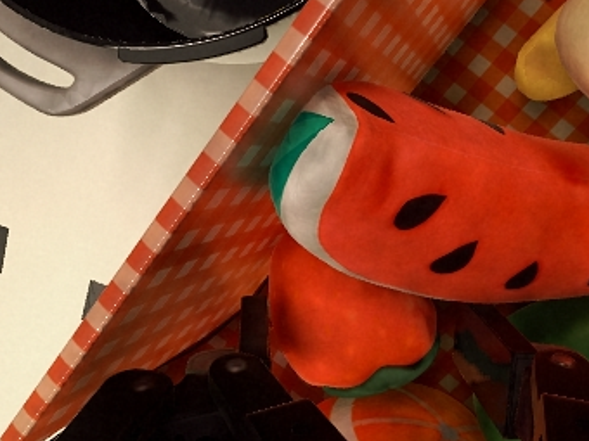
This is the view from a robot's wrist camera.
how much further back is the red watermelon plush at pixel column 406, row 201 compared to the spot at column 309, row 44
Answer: 0.025 m.
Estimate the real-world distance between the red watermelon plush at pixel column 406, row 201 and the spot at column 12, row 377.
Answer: 0.206 m.
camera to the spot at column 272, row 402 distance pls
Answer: 0.111 m.
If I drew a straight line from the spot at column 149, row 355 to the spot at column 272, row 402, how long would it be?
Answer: 0.059 m.
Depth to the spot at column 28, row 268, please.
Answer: 0.237 m.
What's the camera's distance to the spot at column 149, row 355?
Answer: 0.159 m.
